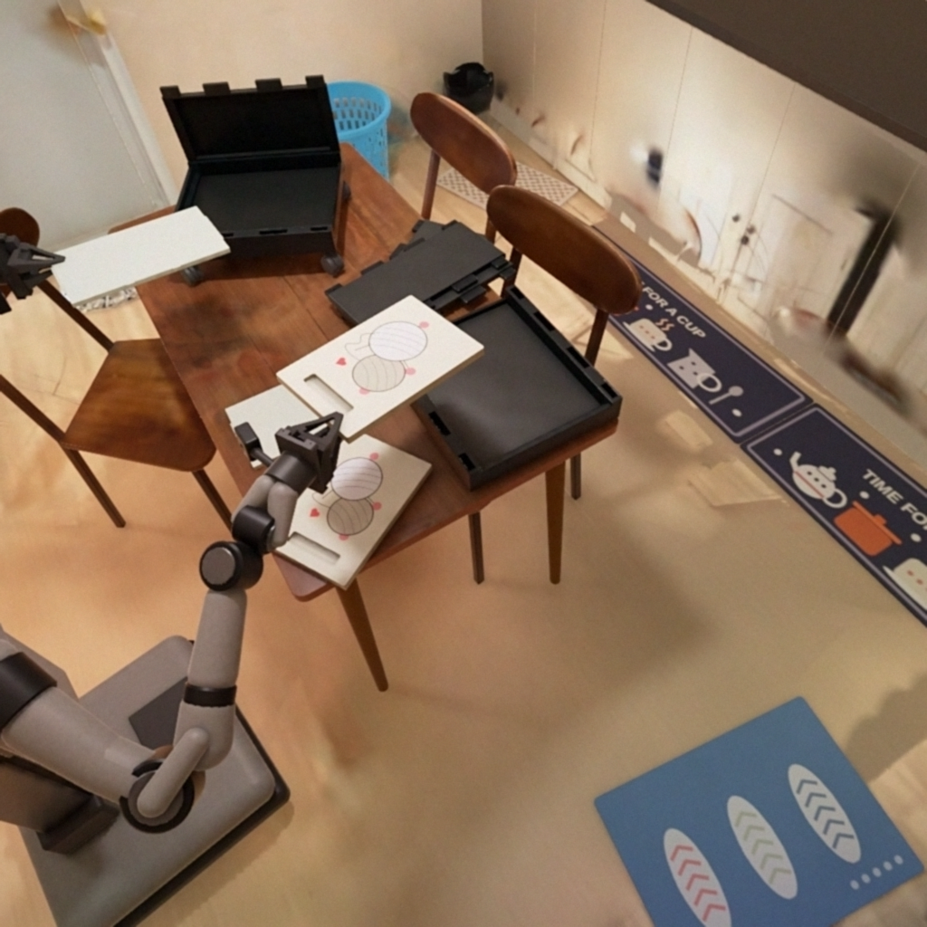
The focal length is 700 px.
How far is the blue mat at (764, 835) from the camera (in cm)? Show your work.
True size ≈ 58.4 cm
Opposite edges: (640, 897), (866, 785)
Apparent size = √((866 − 640)² + (897 − 785)²) = 252 px
Distance from the camera = focal length × true size / apparent size = 700 × 58.4 / 252 = 162.2 cm
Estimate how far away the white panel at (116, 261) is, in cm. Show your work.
True size ≈ 29.0 cm
Opposite edges: (58, 282), (213, 227)
Apparent size = √((213 − 58)² + (282 − 227)²) = 164 px
Distance from the camera = focal length × true size / apparent size = 700 × 29.0 / 164 = 123.8 cm
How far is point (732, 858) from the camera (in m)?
1.546
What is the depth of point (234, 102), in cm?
160.8
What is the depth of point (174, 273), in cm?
165.2
